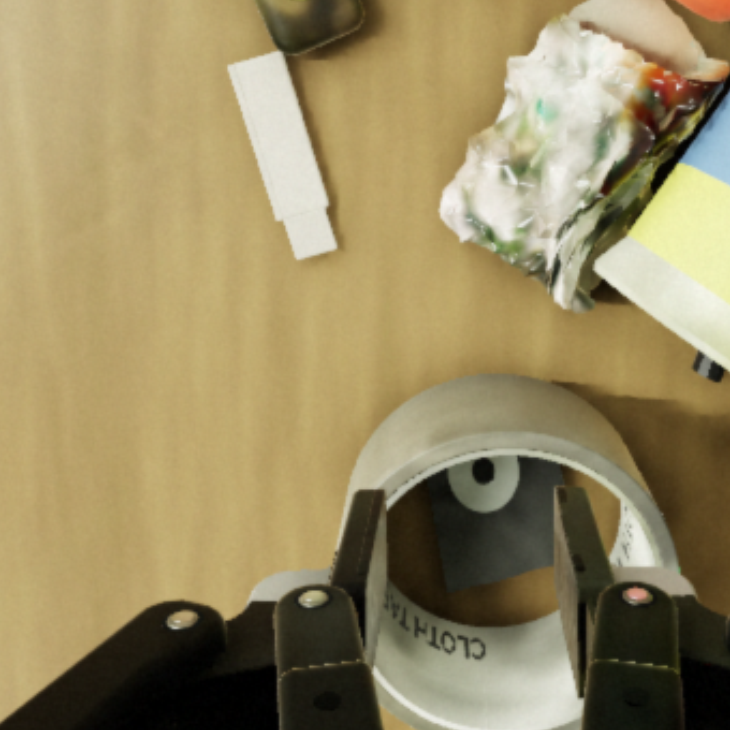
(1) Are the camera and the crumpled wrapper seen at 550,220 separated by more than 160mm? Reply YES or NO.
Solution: YES
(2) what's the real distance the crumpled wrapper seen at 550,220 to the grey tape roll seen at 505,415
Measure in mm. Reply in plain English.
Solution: The grey tape roll seen at 505,415 lies at a distance from the crumpled wrapper seen at 550,220 of about 51mm.
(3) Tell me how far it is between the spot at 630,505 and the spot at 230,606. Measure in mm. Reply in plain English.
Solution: The estimated distance from the spot at 230,606 to the spot at 630,505 is 132mm.
